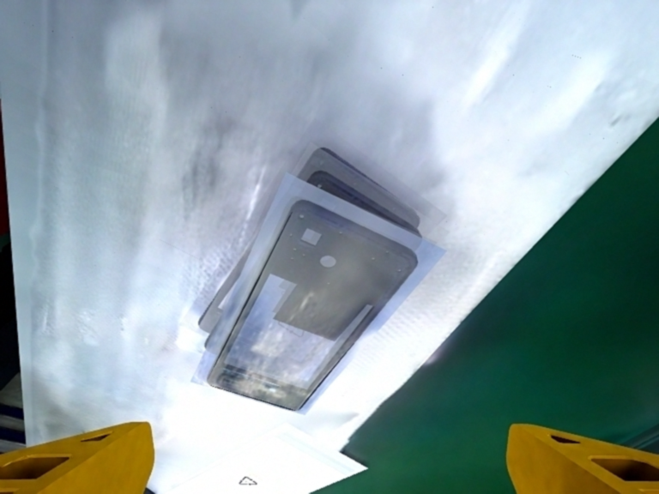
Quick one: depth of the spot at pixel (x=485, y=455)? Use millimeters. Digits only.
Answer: 354
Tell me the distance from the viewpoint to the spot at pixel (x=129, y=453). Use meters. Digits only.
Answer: 0.080
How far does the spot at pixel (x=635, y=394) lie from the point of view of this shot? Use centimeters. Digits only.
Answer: 29.3
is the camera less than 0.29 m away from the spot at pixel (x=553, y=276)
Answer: Yes
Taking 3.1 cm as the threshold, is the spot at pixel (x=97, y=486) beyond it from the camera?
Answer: Yes
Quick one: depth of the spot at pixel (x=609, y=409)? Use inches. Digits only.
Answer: 12.0
